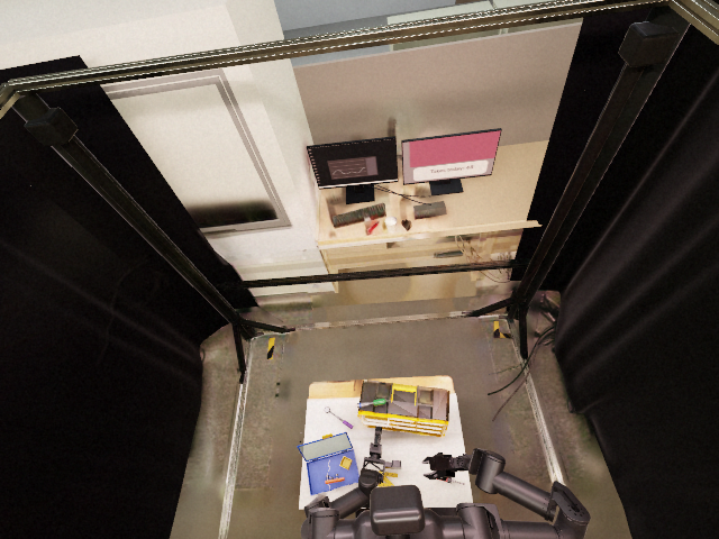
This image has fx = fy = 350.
(1) Estimate how far the keyboard at column 337, row 220 lies from pixel column 655, row 314 in the physical scene. (in metres)
Solution: 1.79
(2) 1 m: is the screen at column 340, row 165 farther than that from the camera? Write 1 for yes and 0 for no.
Solution: 1
(3) Along the viewing direction, how far away is pixel column 410, row 149 (metres)?
Solution: 2.24
(4) which of the keyboard at column 337, row 220 and pixel column 319, row 524 does the camera see from farther away
Solution: keyboard at column 337, row 220
(5) Give an estimate of the distance between the screen at column 340, row 165 and pixel column 94, row 456. (in metres)
Solution: 2.08
(6) Tell me if pixel column 655, row 314 is nearer to the camera than 4 m. Write 1 for yes and 0 for no.
Solution: 1
